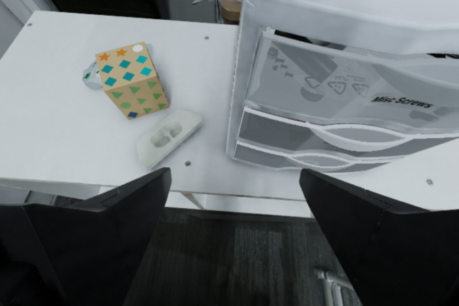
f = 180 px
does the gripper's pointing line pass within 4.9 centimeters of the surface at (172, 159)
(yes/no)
No.
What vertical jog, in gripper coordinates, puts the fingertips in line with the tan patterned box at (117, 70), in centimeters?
Up 6.6 centimeters.
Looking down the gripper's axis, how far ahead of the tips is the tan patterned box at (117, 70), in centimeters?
11.9 centimeters.
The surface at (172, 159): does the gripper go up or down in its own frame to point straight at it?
Down.
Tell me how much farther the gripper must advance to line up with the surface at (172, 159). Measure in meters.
0.107 meters.
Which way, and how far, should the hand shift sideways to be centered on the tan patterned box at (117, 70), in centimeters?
Left 12.4 centimeters.
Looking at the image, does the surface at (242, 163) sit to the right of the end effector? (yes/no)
Yes.
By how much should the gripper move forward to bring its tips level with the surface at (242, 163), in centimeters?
10.6 centimeters.
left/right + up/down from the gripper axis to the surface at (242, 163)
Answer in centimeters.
Right 1.7 centimeters / down 4.1 centimeters.
